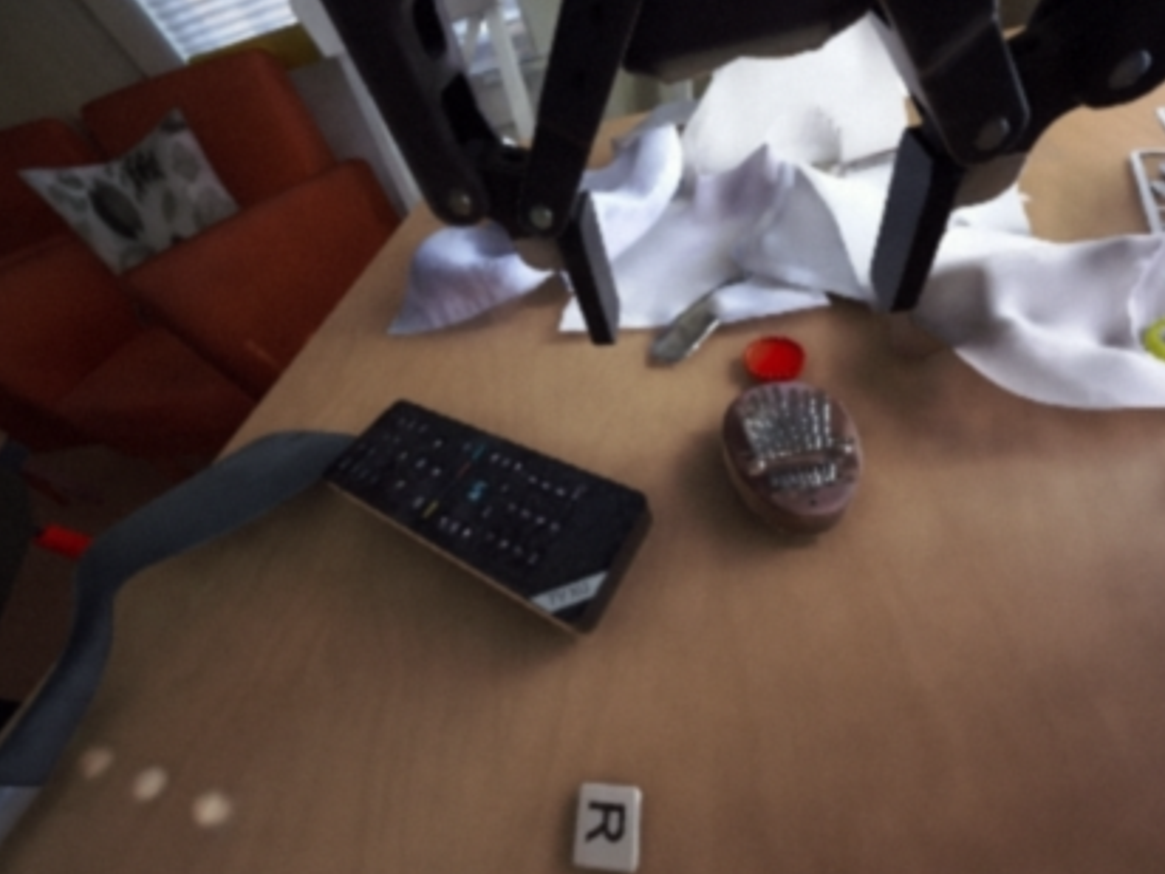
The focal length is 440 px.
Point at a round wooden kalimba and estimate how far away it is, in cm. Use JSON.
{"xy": [770, 462], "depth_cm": 16.9}
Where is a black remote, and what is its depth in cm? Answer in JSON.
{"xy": [535, 547], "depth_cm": 16.6}
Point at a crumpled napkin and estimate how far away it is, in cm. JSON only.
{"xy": [1039, 323], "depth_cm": 18.7}
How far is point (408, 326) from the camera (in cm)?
32.7
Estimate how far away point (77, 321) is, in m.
1.097
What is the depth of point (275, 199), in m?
0.942
